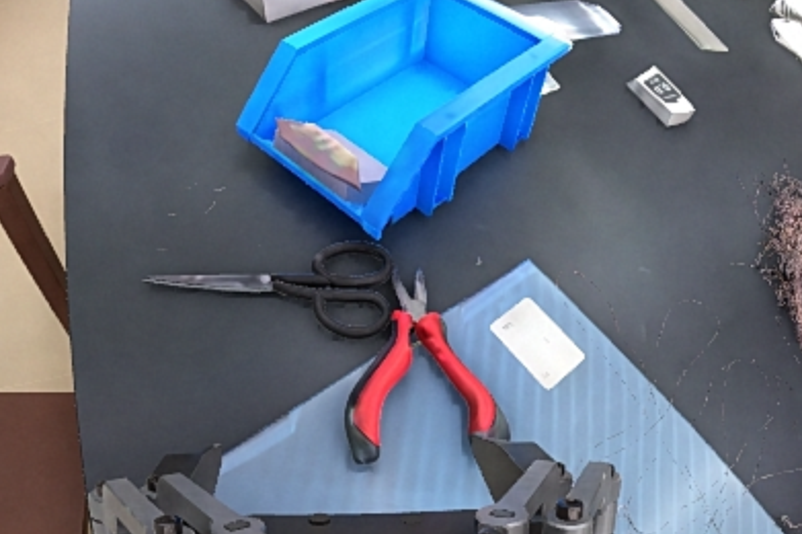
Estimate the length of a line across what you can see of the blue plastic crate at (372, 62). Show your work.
Physical size ≈ 14.3 cm
Opposite edges: (318, 20), (488, 151)
Apparent size = √((488 − 318)² + (151 − 20)²) = 215 px
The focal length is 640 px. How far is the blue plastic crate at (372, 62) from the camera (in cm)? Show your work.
Distance from the camera = focal length × physical size / apparent size = 640 × 14.3 / 215 = 42.6 cm
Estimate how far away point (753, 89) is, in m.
0.491
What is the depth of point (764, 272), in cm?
37.3
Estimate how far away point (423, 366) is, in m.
0.337
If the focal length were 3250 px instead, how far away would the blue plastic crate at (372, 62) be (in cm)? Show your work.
Distance from the camera = focal length × physical size / apparent size = 3250 × 14.3 / 215 = 216.2 cm
